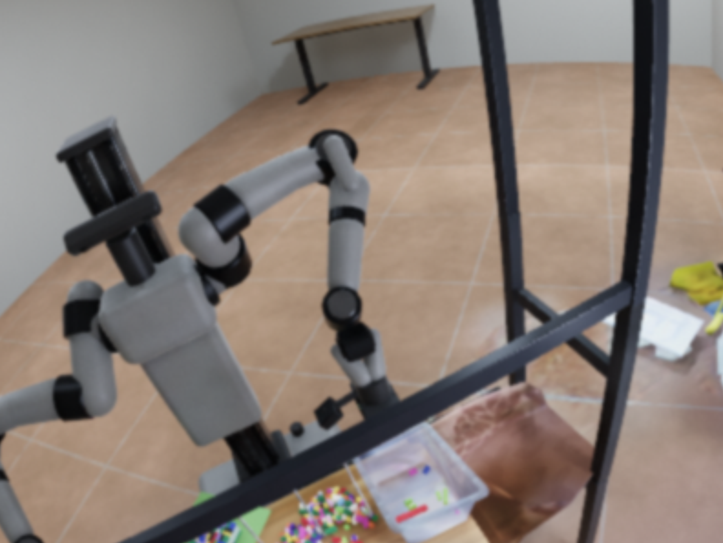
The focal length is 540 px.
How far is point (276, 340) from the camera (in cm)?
225.4
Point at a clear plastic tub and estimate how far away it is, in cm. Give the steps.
Position in the image: (444, 463)
Edges: (377, 507), (462, 460)
Size in the image = √((462 - 377)² + (507 - 460)²) = 97 px
Real size ≈ 17.2 cm
Distance = focal length × real size / size in the image = 540 × 17.2 / 97 = 95.8 cm
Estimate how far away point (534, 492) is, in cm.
101.2
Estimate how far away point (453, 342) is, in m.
2.023
